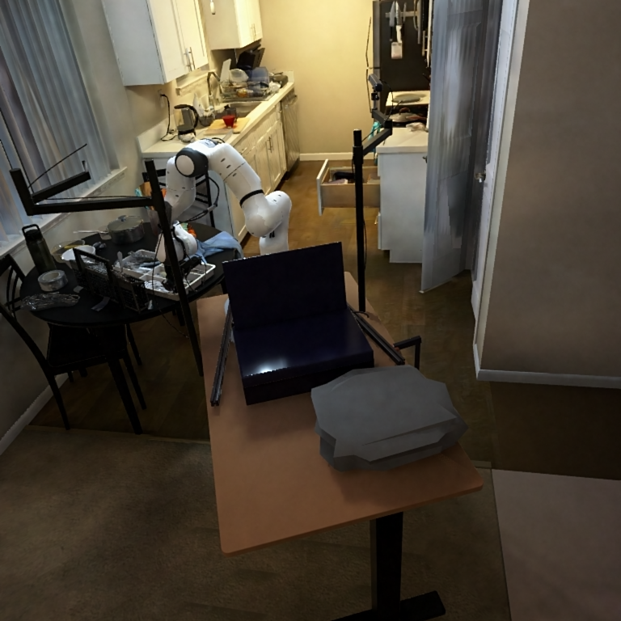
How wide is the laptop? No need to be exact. 0.4 metres.
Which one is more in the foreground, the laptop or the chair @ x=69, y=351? The laptop.
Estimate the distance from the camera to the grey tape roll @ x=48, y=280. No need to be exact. 2.5 metres.
